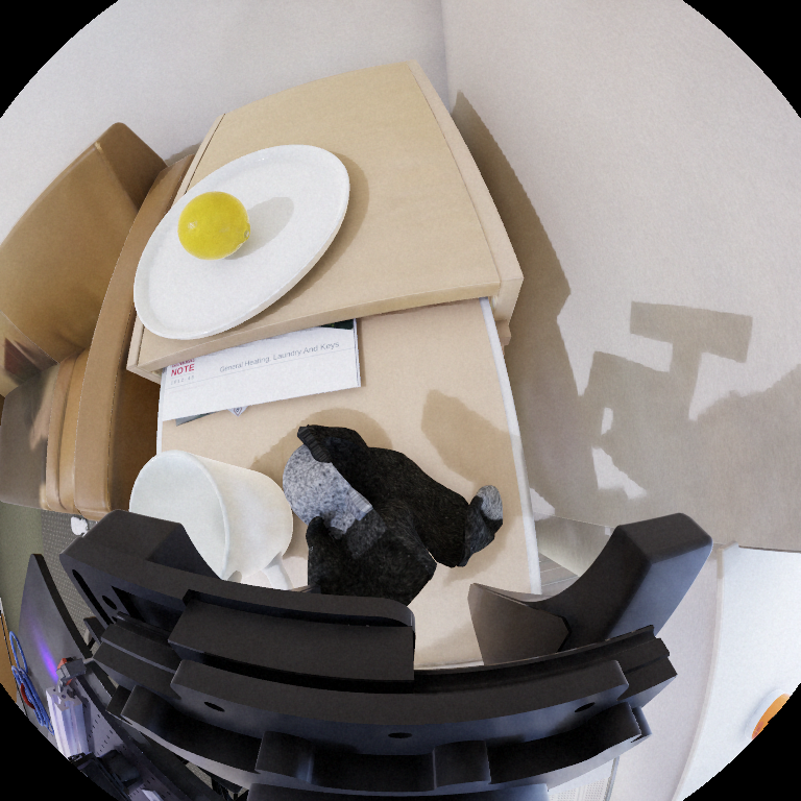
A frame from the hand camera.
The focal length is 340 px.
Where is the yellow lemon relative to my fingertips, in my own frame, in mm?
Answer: left 161 / up 207 / forward 151
